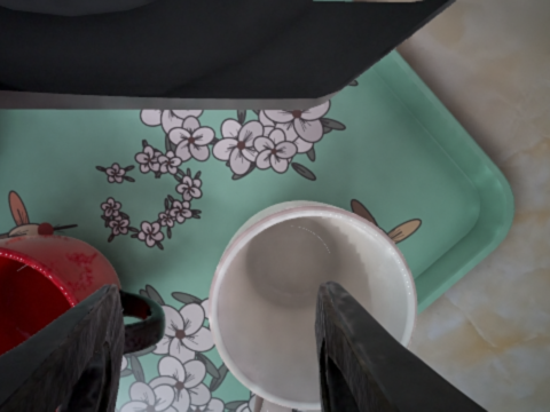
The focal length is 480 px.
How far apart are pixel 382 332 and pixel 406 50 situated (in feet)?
0.782

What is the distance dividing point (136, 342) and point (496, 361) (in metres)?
0.222

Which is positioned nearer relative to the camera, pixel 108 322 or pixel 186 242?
pixel 108 322

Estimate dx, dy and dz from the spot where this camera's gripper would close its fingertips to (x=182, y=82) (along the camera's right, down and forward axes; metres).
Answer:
(0.009, -0.031, -0.089)

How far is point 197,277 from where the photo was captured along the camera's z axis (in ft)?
0.946

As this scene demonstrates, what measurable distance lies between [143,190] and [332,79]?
0.896ft

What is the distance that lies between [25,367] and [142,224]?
0.718 ft

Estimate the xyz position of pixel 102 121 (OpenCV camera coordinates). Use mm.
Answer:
(-102, -50, 278)

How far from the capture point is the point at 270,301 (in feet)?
0.913

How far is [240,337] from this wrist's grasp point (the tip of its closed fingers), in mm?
110

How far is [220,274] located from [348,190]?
0.129 meters

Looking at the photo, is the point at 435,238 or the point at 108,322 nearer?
the point at 108,322

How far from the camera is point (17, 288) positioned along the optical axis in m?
0.275

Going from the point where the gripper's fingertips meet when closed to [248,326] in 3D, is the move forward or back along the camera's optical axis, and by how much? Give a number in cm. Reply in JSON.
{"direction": "forward", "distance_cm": 12.5}

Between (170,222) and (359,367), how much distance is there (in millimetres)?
226

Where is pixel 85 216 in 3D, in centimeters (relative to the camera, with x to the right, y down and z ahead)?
(-11.5, 0.7, 28.2)

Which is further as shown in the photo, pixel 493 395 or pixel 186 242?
pixel 493 395

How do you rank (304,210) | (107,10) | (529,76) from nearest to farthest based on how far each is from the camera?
(107,10) < (304,210) < (529,76)

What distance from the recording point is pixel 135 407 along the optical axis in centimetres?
29.4

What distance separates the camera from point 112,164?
0.919ft

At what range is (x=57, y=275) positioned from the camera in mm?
199

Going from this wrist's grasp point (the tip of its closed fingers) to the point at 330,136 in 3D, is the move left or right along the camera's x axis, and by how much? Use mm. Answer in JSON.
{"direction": "right", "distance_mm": 46}

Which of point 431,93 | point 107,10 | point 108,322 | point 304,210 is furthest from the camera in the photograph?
point 431,93

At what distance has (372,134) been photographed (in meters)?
0.286

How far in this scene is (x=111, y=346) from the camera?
102 mm

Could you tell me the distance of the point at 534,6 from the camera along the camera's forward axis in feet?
0.940

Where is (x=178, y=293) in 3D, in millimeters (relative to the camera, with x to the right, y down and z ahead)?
(-59, 54, 289)
